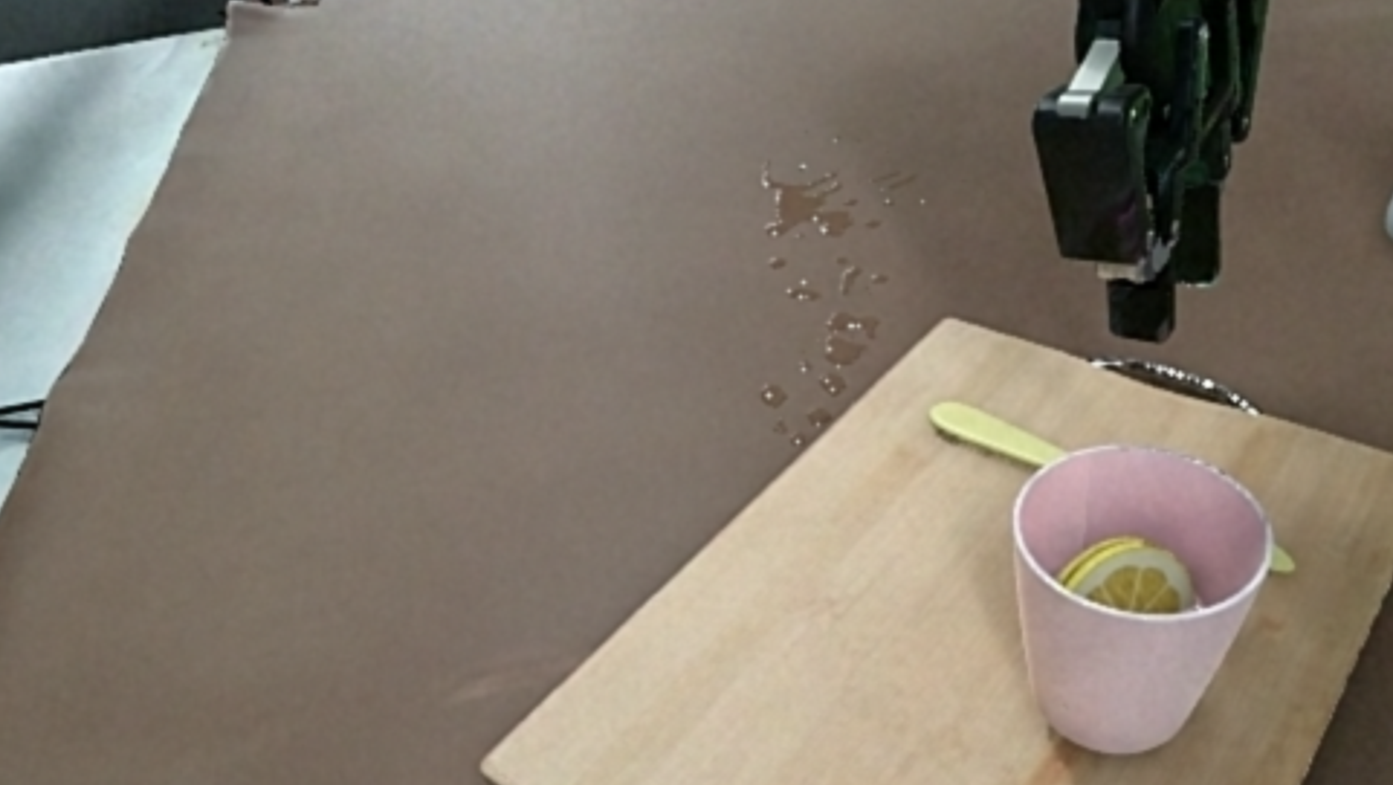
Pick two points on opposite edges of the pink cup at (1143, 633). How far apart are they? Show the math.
True span ≈ 10.0 cm
Opposite edges: (1143, 446), (1143, 749)
Span in pixels = 749 − 446 = 303 px
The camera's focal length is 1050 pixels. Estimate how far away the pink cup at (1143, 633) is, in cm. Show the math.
Distance from the camera = focal length × true span ÷ span in pixels = 1050 × 10.0 ÷ 303 = 34.7 cm
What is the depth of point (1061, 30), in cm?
88.6
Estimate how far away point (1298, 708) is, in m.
0.37
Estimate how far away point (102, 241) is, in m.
0.79
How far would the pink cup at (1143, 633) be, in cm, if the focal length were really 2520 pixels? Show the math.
Distance from the camera = focal length × true span ÷ span in pixels = 2520 × 10.0 ÷ 303 = 83.2 cm
